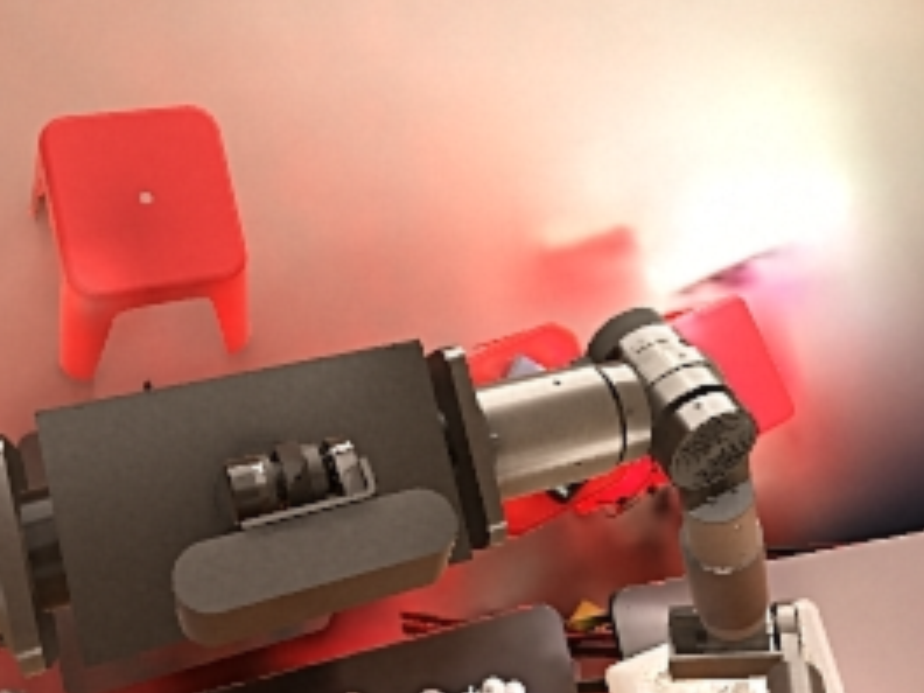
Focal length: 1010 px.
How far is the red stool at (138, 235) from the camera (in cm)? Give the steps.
Physical size ≈ 27.7 cm
Endpoints: (56, 250), (240, 218)
Size in the image = √((240 − 56)² + (250 − 218)²) = 187 px
Distance = focal length × physical size / size in the image = 1010 × 27.7 / 187 = 149.6 cm
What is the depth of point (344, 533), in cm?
55.6
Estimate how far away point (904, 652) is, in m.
1.561
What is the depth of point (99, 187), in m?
1.549
